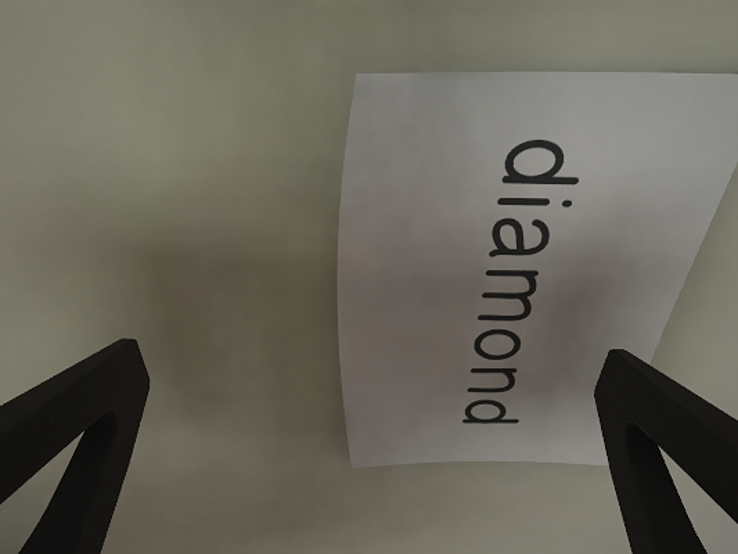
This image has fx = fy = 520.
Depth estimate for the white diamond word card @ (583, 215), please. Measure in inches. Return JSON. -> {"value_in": 4.9}
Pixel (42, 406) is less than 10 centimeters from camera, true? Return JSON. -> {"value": true}
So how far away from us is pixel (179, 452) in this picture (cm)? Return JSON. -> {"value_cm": 17.9}
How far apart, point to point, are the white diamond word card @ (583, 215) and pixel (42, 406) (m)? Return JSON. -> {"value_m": 0.116}
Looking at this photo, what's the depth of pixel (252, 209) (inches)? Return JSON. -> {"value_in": 5.0}
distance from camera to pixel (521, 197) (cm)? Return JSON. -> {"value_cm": 12.3}
